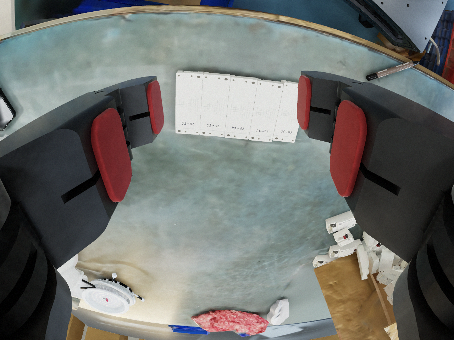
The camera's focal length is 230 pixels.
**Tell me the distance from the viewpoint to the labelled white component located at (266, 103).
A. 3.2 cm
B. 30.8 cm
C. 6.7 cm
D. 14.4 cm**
B

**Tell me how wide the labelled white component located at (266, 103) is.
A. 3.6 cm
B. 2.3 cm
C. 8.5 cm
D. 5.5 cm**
A

